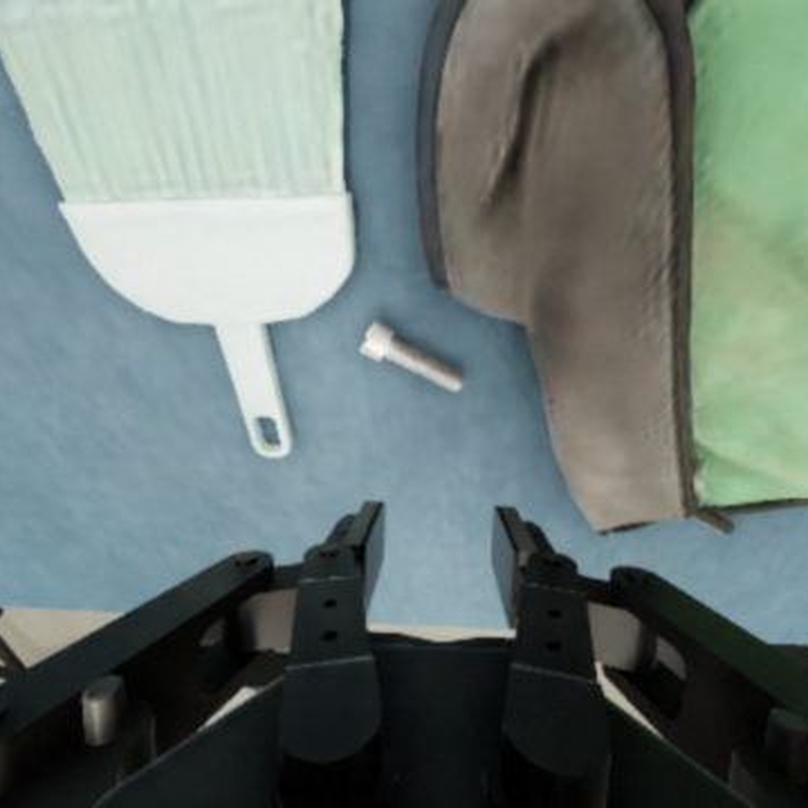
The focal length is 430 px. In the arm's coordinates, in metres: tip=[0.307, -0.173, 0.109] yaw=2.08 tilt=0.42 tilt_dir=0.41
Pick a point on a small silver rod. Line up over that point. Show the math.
Small silver rod: at (432, 369)
Where the gripper would land: (448, 405)
Gap right in the picture ≈ -0.008 m
Gap up in the picture ≈ 0.025 m
Picture right, in the arm's axes = (cos(yaw), sin(yaw)) = (cos(2.08), sin(2.08)) = (-0.487, 0.873)
Picture up, in the arm's axes = (-sin(yaw), cos(yaw)) = (-0.873, -0.487)
Move = gap right × picture right + gap up × picture up = -0.008 × (-0.487, 0.873) + 0.025 × (-0.873, -0.487) = (-0.018, -0.019) m
Goal = tip + move = (0.307, -0.173) + (-0.018, -0.019) = (0.289, -0.192) m
Length of the move = √((-0.018)² + (-0.019)²) = 0.026 m
Lined up before the move (within 0.02 m)? 0.026 ≥ 0.02, so no
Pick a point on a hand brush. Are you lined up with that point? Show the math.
Hand brush: at (203, 115)
Where the gripper would land: (448, 405)
Gap right in the picture ≈ -0.092 m
Gap up in the picture ≈ 0.121 m
Picture right, in the arm's axes = (cos(yaw), sin(yaw)) = (cos(2.08), sin(2.08)) = (-0.487, 0.873)
Picture up, in the arm's axes = (-sin(yaw), cos(yaw)) = (-0.873, -0.487)
Move = gap right × picture right + gap up × picture up = -0.092 × (-0.487, 0.873) + 0.121 × (-0.873, -0.487) = (-0.061, -0.139) m
Goal = tip + move = (0.307, -0.173) + (-0.061, -0.139) = (0.246, -0.312) m
Length of the move = √((-0.061)² + (-0.139)²) = 0.152 m
Lined up (within 0.02 m)? 0.152 ≥ 0.02, so no
